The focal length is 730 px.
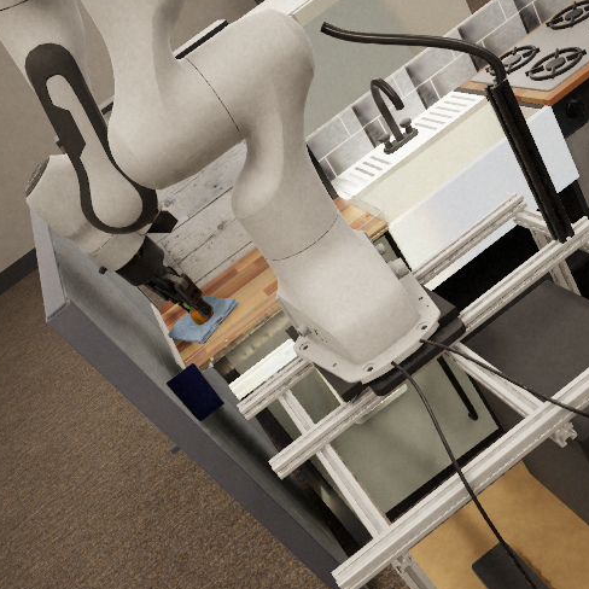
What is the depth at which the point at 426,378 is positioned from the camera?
1.306 m

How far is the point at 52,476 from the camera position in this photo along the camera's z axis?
7.364 ft

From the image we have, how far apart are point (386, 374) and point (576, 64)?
2.305 feet

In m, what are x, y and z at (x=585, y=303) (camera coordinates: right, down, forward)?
(0.364, 0.011, 0.917)

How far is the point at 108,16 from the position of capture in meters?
0.751

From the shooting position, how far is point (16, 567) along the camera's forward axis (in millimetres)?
1968

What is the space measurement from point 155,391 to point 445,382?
1.860ft

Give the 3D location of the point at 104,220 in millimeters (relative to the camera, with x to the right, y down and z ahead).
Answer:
(-251, -98, 969)

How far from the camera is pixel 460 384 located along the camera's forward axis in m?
1.334

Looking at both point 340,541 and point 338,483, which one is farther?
point 340,541

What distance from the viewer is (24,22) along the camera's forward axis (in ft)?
2.897

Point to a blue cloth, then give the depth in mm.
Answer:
[221,310], 1215 mm

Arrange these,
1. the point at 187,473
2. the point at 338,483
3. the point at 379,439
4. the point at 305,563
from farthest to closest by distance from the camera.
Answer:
the point at 187,473, the point at 379,439, the point at 305,563, the point at 338,483

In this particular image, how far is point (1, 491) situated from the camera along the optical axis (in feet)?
7.686

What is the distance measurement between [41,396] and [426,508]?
7.630 ft

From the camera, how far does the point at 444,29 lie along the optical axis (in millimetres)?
2041

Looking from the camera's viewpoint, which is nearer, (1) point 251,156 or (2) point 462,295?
(1) point 251,156

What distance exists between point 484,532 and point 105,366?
59.3cm
